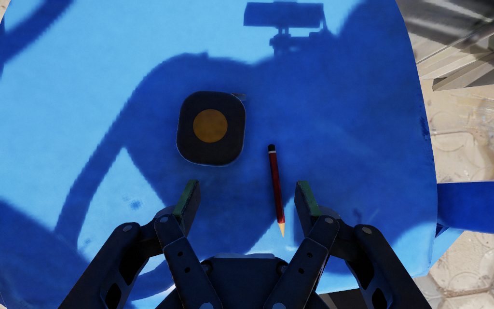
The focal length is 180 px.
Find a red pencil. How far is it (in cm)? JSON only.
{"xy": [274, 163], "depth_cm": 17.8}
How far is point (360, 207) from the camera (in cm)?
17.8
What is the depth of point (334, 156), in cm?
18.2
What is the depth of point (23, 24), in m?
0.166
